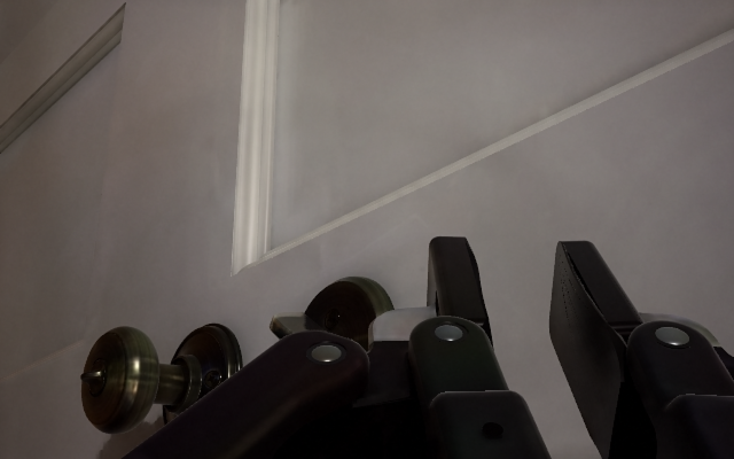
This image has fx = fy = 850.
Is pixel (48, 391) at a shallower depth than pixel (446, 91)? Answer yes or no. no
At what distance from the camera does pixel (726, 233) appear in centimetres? ~25.2 centimeters
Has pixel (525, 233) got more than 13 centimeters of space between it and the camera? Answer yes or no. yes
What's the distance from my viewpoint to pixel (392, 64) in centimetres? ~42.2 centimeters
